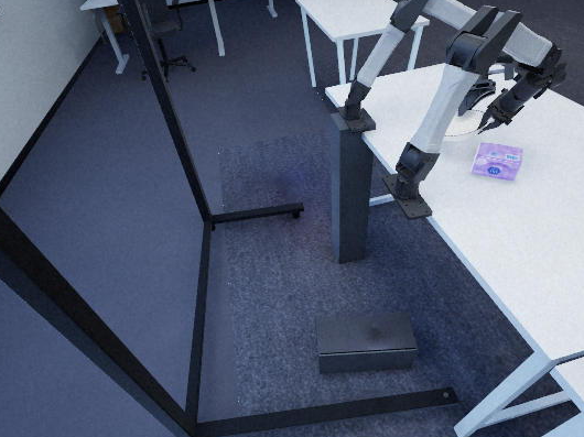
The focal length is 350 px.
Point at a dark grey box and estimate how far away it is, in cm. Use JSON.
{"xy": [367, 341], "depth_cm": 135.8}
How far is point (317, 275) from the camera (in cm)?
182.5
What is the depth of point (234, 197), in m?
2.363
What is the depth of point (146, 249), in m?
2.101
